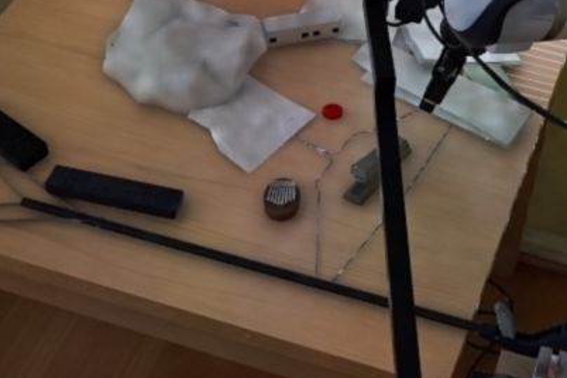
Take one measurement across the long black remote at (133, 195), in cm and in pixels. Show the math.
True size ~ 19.7 cm
Endpoints: (48, 178), (181, 205)
Size in the image = sqrt((181 - 48)**2 + (205 - 178)**2) = 136 px
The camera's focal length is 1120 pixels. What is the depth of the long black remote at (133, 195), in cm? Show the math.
Depth = focal length * true size / size in the image = 1120 * 19.7 / 136 = 162.2 cm
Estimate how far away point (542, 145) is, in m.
2.174
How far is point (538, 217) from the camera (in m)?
2.466
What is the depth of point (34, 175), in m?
1.632
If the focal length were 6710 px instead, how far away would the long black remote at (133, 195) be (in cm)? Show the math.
Depth = focal length * true size / size in the image = 6710 * 19.7 / 136 = 972.0 cm
